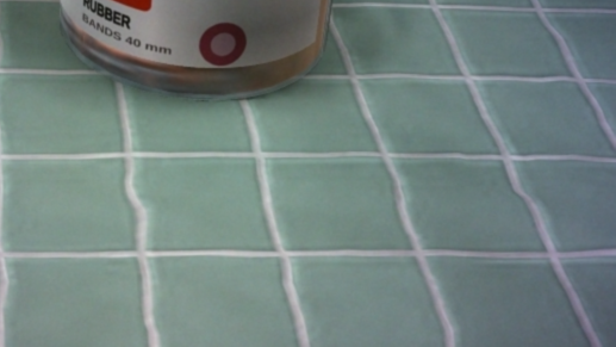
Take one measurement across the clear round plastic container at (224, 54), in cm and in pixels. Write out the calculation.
Actual size: about 8.5 cm
Edge pixels: (59, 6), (331, 14)
Size in the image = sqrt((331 - 59)^2 + (14 - 6)^2) = 272 px
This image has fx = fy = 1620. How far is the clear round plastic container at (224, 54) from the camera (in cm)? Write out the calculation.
Depth = focal length * actual size / size in the image = 1620 * 8.5 / 272 = 50.6 cm
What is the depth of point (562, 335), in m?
0.419
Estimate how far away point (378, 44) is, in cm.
53.5
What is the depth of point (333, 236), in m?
0.444
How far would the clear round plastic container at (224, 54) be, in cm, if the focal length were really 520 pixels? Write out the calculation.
Depth = focal length * actual size / size in the image = 520 * 8.5 / 272 = 16.2 cm
